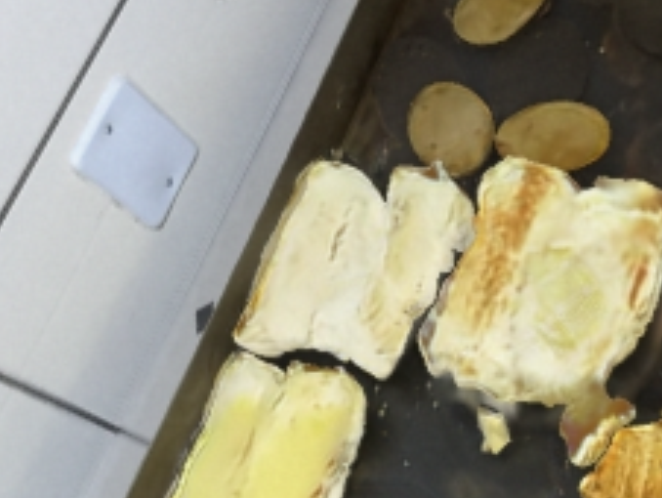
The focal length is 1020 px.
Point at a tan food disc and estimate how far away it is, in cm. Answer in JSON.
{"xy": [467, 127], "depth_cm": 82.7}
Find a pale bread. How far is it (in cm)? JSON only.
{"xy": [367, 276], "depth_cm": 78.0}
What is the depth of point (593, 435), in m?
0.642
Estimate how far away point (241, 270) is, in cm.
80.0
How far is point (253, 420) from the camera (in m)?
0.761
